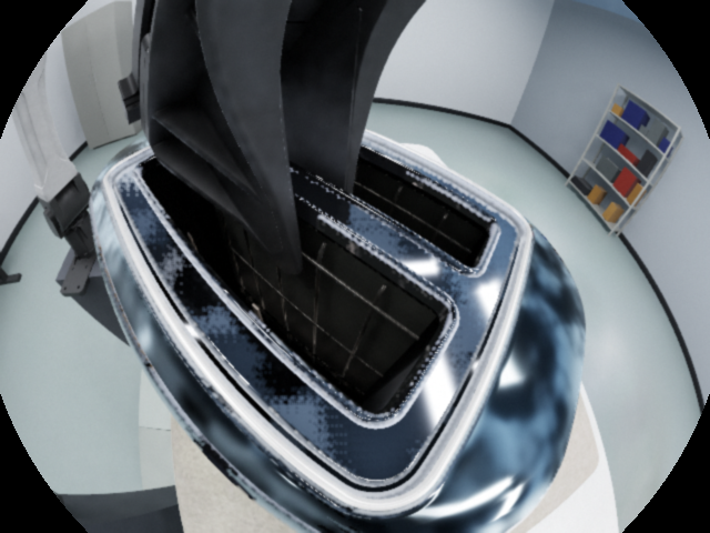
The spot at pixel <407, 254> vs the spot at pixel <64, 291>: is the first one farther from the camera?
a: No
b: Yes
a
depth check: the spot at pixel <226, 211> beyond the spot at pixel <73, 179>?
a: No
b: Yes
a
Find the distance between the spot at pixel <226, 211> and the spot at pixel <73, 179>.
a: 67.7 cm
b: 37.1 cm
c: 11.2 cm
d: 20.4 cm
b
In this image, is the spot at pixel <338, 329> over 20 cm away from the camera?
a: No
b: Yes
a
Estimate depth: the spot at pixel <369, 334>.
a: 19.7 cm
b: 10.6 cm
b
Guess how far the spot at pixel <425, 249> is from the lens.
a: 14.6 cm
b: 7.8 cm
b
